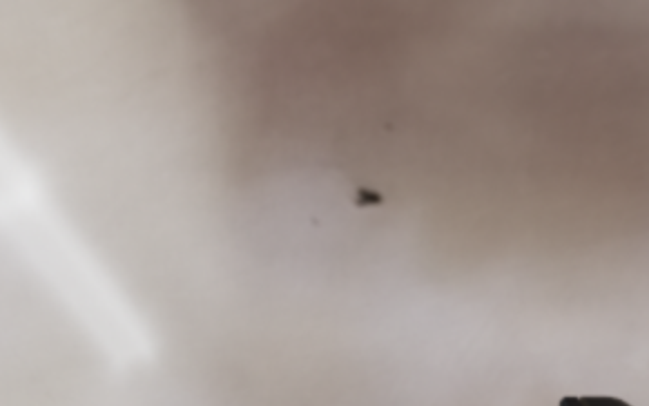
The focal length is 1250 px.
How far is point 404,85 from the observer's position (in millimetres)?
134

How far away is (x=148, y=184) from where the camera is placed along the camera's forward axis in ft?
0.46

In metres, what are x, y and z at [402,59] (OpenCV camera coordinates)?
(0.008, -0.015, 0.132)

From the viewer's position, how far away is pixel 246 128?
13.7 cm

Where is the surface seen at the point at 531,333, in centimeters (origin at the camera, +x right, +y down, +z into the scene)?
(2.6, 1.6, 15.8)

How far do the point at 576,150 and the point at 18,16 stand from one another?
0.203ft

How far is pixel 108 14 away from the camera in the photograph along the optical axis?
0.418ft

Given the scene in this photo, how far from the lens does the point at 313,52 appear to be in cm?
13.1

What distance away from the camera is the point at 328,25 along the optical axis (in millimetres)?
129

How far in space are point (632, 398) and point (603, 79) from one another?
0.05 metres

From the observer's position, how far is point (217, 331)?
6.15 inches

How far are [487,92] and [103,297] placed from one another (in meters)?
0.05

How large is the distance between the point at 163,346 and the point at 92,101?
3.8cm

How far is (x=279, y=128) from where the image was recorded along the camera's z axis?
0.14 meters

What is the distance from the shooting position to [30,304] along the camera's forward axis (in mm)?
153

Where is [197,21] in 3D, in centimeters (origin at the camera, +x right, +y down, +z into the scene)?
(-1.3, -1.9, 12.8)

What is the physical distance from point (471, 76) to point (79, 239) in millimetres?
50
